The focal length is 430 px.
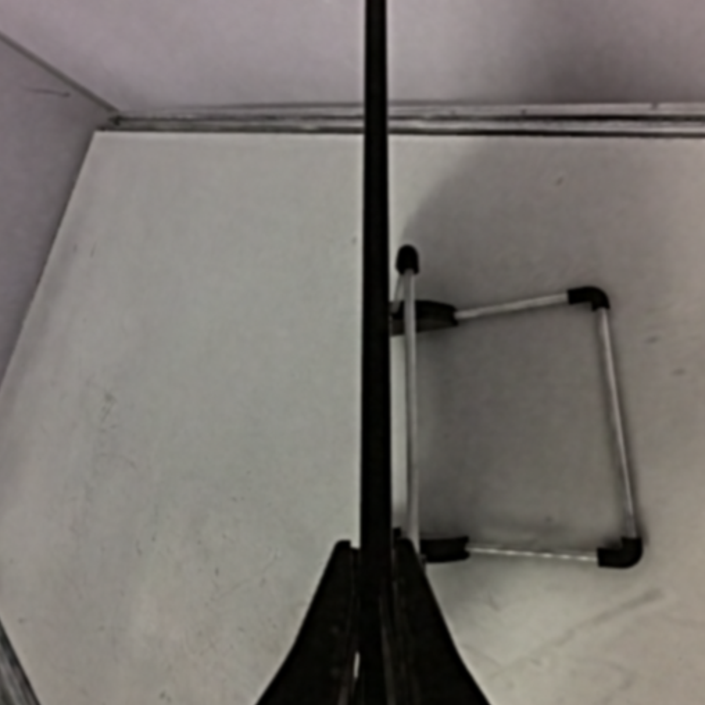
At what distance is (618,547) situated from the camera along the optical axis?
0.222m

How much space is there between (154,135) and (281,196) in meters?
0.312

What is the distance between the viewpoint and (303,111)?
487mm

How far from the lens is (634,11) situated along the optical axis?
0.241 meters

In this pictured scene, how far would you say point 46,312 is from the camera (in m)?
0.734

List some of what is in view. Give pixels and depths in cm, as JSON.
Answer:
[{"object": "easel", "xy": [401, 314], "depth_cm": 29.6}]

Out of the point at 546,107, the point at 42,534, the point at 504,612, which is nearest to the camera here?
the point at 504,612

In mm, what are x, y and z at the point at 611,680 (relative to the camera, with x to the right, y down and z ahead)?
(138, 175, 210)

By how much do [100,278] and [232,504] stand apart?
1.391ft

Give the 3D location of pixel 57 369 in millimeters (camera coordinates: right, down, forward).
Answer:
(-421, 29, 668)

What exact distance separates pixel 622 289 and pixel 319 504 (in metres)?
0.264

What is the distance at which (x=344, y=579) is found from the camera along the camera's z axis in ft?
0.254

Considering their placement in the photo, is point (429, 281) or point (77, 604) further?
point (77, 604)

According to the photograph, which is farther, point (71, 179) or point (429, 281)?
point (71, 179)

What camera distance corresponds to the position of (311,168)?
44.0 cm

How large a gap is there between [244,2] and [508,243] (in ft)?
0.989

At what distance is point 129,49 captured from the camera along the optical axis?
56.2cm

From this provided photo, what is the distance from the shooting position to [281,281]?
1.411ft
